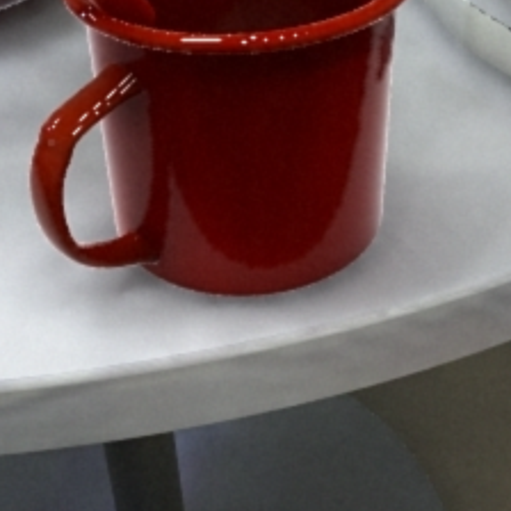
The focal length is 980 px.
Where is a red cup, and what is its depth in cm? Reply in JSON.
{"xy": [265, 42], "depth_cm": 21.7}
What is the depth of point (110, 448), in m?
0.888
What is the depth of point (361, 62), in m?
0.237
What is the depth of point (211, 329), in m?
0.258
